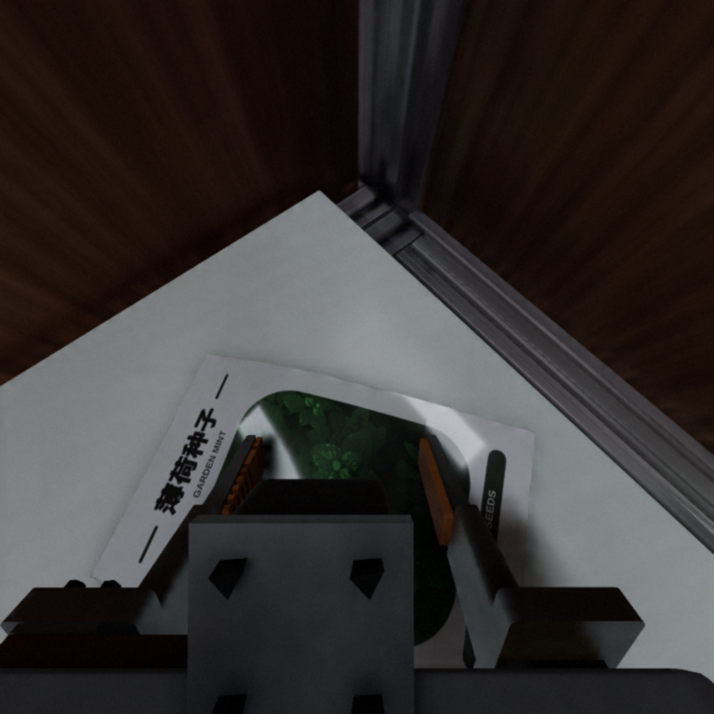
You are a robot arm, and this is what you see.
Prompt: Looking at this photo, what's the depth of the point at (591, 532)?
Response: Roughly 13.0 centimetres.

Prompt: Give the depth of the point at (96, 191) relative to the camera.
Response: Maybe 13.2 centimetres.

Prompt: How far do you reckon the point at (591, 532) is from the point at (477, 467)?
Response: 5.6 centimetres or so.

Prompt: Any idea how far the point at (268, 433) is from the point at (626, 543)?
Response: Around 16.7 centimetres, point to point.

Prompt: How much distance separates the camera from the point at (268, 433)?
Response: It's about 14.0 centimetres away.

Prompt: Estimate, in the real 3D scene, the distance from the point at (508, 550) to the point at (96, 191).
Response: approx 23.9 centimetres

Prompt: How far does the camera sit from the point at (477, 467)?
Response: It's 13.6 centimetres away.

